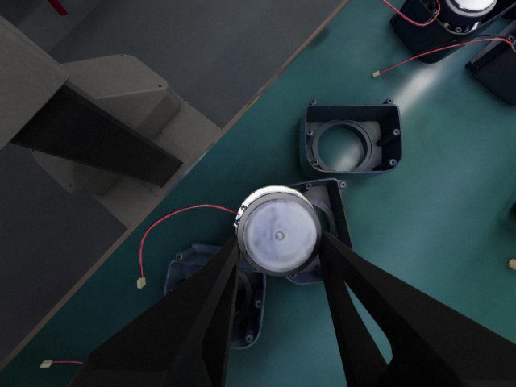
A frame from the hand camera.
Question: Work out whether, in its camera frame, the gripper shifts up or down to point straight at the dark housing at pixel <387, 150>.
Answer: up

Question: Robot, how far forward along the tool axis is the dark housing at pixel <387, 150> from your fingertips? Use millimetres. Leave out the unit.
Answer: 95

Question: How much left-right adjustment before the fingers are lined up with the dark housing at pixel <387, 150>? Use millimetres. Leave out the unit. Positive means right.
Answer: 102

